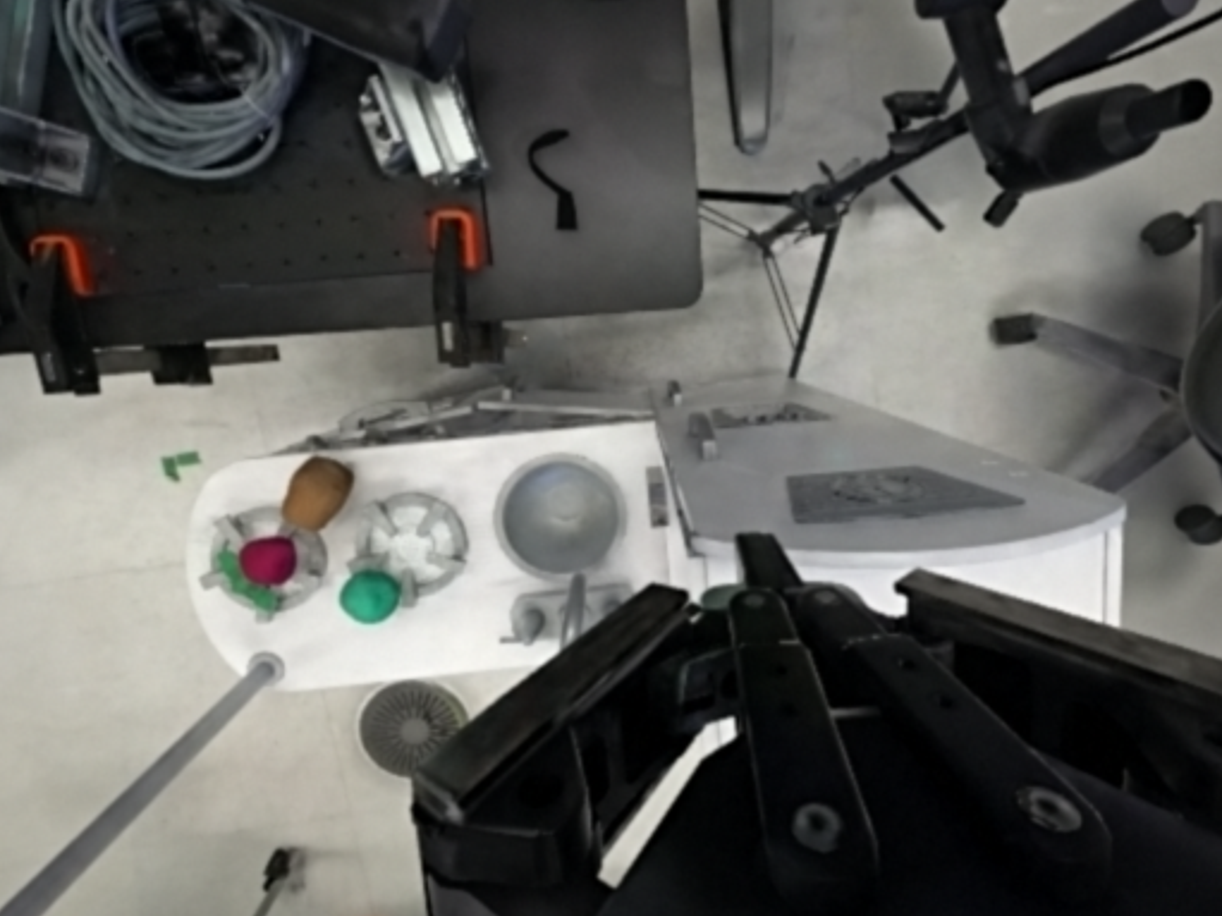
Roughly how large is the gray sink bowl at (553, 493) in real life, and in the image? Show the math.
Real size ≈ 16.5 cm
Edge pixels: (513, 564), (606, 471)
Size in pixels = √((606 - 513)² + (564 - 471)²) = 132 px
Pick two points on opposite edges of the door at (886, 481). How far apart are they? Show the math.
Real size ≈ 26.6 cm
Edge pixels: (674, 481), (1078, 481)
Size in pixels = 1078 - 674 = 404 px
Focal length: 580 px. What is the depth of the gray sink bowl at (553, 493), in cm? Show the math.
Distance = focal length × real size / size in pixels = 580 × 16.5 / 132 = 72.5 cm
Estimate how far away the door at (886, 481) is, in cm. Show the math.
Distance = focal length × real size / size in pixels = 580 × 26.6 / 404 = 38.2 cm
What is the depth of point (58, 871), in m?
0.445
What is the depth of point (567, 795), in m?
0.074
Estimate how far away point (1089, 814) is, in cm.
6.4
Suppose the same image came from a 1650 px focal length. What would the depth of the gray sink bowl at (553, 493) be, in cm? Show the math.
Distance = focal length × real size / size in pixels = 1650 × 16.5 / 132 = 206.2 cm
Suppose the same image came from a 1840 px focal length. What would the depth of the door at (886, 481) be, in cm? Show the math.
Distance = focal length × real size / size in pixels = 1840 × 26.6 / 404 = 121.1 cm
